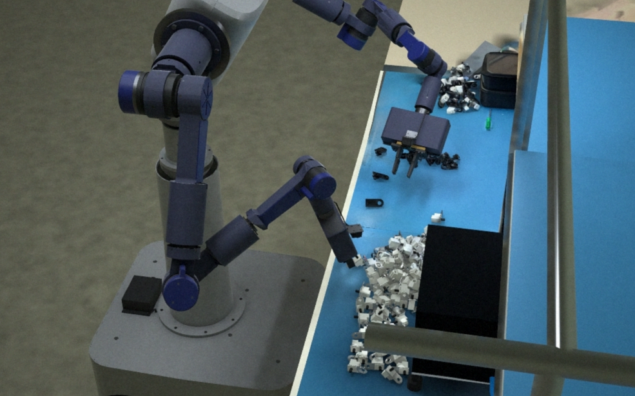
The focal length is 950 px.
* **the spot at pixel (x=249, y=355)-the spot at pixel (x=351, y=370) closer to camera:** The spot at pixel (x=351, y=370).
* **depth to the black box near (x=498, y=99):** 9 feet.
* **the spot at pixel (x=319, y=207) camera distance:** 7 feet.
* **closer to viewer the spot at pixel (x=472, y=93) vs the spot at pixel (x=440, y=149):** The spot at pixel (x=440, y=149).
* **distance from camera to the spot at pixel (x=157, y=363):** 8 feet.
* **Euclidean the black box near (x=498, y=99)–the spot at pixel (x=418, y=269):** 3 feet.
